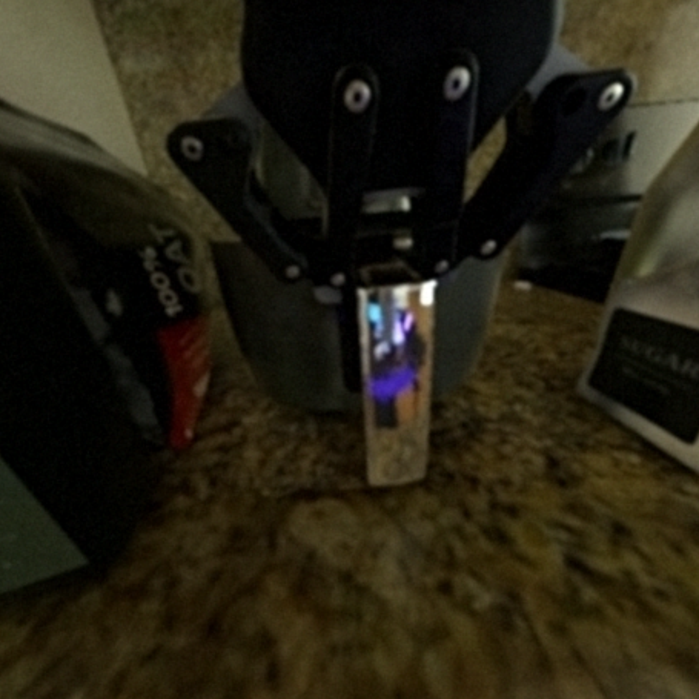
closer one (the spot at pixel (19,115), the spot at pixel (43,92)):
the spot at pixel (19,115)
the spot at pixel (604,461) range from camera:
18.5 cm
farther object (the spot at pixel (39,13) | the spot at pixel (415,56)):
the spot at pixel (39,13)
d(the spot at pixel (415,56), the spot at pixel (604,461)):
24.7 cm
